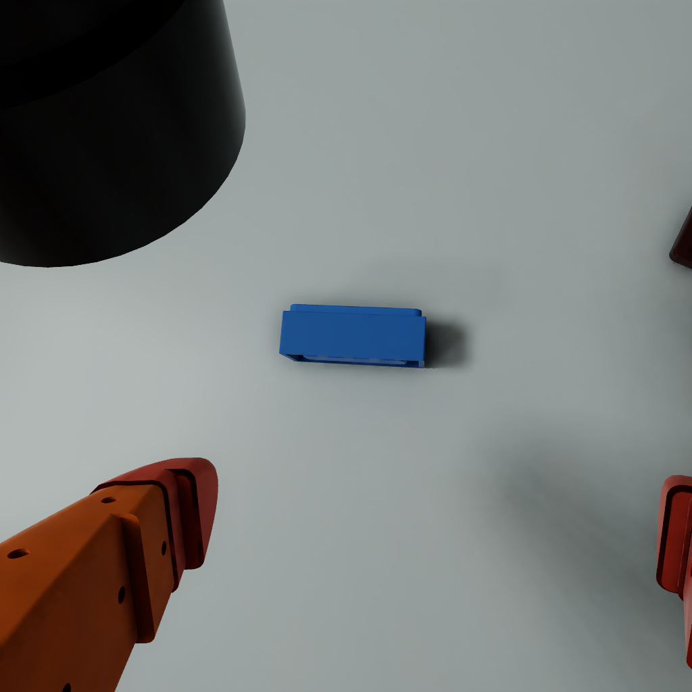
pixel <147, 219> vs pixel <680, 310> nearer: pixel <147, 219>
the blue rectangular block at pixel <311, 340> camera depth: 12.3 cm
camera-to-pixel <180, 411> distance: 14.1 cm
